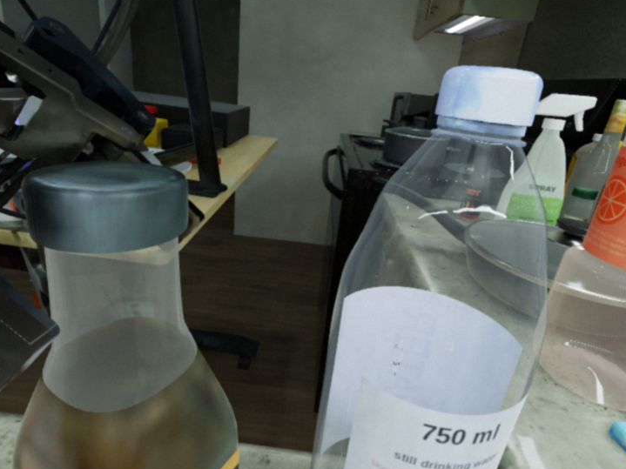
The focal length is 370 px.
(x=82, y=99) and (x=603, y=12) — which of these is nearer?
(x=82, y=99)

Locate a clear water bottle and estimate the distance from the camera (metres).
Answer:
(422,347), 0.119 metres

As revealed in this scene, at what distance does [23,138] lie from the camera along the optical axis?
13.3 cm

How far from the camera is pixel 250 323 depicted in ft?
5.927

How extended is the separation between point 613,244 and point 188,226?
1.145 ft

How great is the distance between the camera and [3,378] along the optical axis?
0.079m

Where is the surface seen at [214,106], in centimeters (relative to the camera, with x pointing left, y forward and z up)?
(28.3, 107.0, 36.7)

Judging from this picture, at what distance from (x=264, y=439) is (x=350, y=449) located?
1245 millimetres

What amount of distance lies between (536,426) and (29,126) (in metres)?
0.395

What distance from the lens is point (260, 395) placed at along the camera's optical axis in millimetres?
1401

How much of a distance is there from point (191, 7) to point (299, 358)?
138.7cm

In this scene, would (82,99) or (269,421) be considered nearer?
(82,99)

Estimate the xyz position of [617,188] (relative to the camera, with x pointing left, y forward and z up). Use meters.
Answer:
(-0.258, 0.318, 0.039)

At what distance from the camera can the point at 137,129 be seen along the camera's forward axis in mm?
164

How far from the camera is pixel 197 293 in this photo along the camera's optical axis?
1998 mm

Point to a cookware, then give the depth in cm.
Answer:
[423, 132], 104.4 cm

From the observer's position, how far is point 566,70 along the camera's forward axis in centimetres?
124.7

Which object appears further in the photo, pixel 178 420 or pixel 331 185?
pixel 331 185

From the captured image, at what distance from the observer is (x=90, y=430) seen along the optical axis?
0.349 feet
